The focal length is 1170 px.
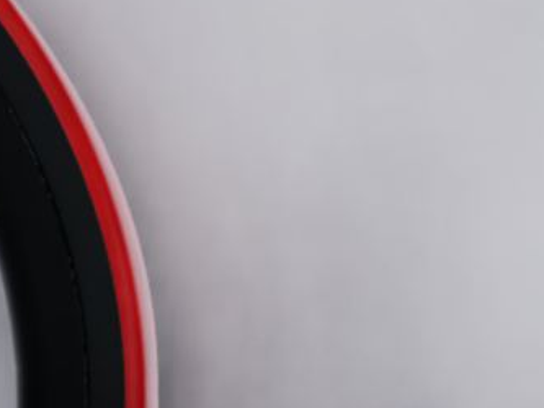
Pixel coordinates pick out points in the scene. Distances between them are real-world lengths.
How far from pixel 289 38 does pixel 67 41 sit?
0.108 ft

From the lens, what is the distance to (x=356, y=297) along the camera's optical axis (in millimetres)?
174

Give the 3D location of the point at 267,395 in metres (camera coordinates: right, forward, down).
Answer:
(-0.001, 0.176, 0.029)

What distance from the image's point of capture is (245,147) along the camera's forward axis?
0.17 meters

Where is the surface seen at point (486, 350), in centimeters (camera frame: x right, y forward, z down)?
(3.2, 17.2, 2.2)

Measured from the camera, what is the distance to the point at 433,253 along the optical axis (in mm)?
172

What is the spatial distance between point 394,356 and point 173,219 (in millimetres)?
39

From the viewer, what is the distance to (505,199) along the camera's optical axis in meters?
0.17

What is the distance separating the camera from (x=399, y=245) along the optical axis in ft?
0.57

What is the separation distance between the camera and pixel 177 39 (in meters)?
0.17

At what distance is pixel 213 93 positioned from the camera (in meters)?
0.17

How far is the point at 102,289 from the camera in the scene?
137mm

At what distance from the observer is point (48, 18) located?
175 mm

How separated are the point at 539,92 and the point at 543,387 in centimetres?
4.4

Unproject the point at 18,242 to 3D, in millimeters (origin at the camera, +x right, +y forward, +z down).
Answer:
(-29, 137, 4)

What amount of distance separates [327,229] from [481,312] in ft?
0.09

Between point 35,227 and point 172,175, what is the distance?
4.0 centimetres
